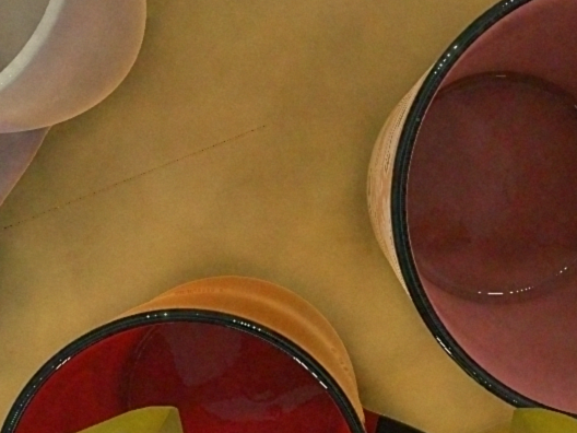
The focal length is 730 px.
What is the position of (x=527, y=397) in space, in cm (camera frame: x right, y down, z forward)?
(4.5, 3.4, 13.3)

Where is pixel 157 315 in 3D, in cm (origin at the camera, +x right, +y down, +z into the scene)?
(-2.9, 2.3, 16.9)

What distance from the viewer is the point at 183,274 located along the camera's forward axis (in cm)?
25.5

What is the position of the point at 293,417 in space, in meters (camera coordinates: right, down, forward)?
(0.002, 0.068, 0.249)

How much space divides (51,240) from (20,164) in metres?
0.044

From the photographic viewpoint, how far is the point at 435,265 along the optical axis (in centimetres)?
24.2

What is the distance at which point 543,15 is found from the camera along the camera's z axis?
0.498 feet

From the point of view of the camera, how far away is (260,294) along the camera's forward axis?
21.5 cm

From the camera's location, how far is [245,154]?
251 millimetres

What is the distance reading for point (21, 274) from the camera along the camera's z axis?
259 millimetres

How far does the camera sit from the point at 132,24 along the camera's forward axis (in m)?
0.200

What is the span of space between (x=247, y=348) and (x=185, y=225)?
0.047 metres

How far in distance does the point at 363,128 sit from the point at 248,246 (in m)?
0.056

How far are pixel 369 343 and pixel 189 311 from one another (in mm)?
101

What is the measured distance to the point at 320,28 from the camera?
0.810 ft

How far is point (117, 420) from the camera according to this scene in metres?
0.091

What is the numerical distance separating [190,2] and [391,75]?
0.071 metres
